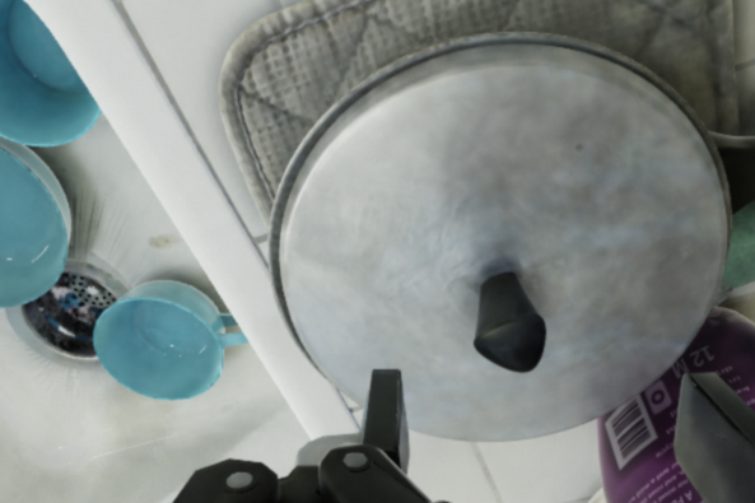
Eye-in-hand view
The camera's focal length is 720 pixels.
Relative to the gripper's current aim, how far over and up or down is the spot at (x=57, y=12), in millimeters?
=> 164 mm left, then 94 mm up
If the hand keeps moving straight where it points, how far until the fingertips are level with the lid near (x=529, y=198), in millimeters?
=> 74 mm
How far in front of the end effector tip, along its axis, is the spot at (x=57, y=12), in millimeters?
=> 136 mm
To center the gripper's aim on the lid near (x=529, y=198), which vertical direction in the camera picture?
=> up
